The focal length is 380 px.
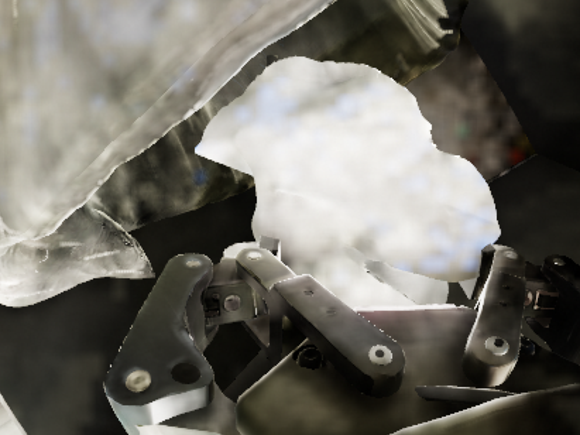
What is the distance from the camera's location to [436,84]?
56.0 cm

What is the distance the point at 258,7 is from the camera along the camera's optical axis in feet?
0.254

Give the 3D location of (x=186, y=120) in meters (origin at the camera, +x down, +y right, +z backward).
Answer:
(-0.113, -0.123, -0.430)

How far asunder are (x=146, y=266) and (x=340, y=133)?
0.250 meters

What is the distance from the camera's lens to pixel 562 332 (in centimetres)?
9.9

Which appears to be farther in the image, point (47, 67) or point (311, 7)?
point (47, 67)

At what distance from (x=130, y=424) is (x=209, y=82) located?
0.085m

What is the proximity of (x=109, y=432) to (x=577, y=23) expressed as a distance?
441mm

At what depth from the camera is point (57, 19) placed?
0.098 meters

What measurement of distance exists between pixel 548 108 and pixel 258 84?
338mm

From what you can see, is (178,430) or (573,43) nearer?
(178,430)

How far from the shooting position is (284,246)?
134 millimetres

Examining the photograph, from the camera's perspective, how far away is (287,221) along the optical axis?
0.127m

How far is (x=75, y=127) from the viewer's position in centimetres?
10.6

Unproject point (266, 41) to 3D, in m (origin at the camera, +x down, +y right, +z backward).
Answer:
(-0.045, -0.007, -0.090)

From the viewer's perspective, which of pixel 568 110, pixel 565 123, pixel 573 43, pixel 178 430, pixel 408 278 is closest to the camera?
pixel 178 430

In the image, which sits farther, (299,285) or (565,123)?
(565,123)

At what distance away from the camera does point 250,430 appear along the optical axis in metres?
0.064

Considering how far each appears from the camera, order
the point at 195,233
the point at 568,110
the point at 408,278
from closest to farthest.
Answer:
the point at 408,278 < the point at 568,110 < the point at 195,233

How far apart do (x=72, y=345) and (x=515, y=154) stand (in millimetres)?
644

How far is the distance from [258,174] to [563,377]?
0.347ft

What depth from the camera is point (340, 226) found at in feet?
0.407

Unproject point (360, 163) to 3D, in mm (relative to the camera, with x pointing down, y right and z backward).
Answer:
(-17, 22, -118)
